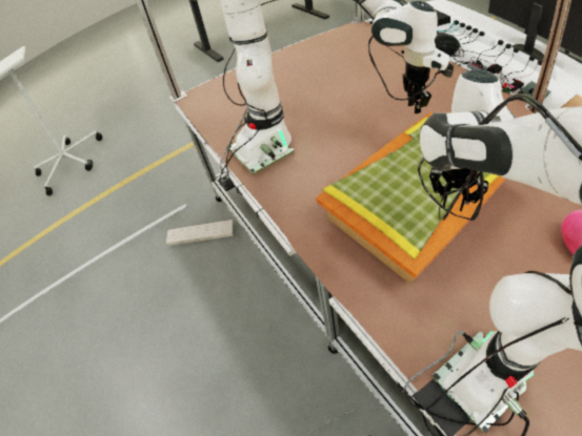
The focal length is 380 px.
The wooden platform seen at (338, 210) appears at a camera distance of 1.0 meters.
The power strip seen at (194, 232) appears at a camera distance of 2.1 meters.
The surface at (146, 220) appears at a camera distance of 2.3 meters.
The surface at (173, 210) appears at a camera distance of 2.3 meters.
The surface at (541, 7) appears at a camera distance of 1.4 meters.
